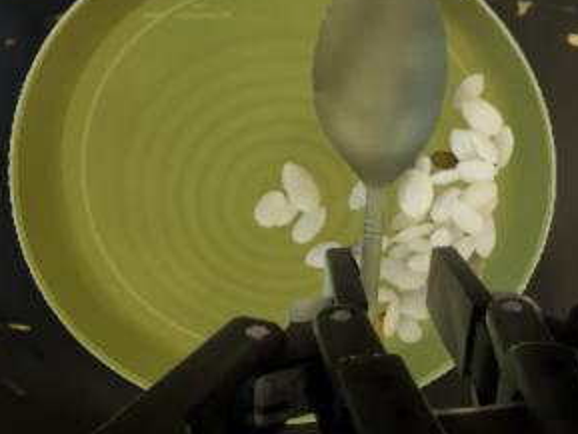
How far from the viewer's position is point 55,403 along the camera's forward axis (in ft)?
0.840

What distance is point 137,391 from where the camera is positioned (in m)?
0.251

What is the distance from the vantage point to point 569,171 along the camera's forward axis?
0.667 ft

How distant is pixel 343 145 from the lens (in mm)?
187

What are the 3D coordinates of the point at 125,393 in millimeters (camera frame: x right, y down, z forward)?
(-75, 82, 252)

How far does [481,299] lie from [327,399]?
0.147 ft

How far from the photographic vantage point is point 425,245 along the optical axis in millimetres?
211

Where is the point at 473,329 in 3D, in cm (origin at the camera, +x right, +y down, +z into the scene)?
(4.4, 2.8, 13.4)

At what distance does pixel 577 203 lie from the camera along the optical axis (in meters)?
0.210

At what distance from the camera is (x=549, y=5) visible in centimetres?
17.4

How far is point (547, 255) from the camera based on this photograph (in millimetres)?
220

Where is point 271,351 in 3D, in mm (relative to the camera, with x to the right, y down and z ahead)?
(-4, 26, 112)

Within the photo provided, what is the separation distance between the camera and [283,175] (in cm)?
19.5
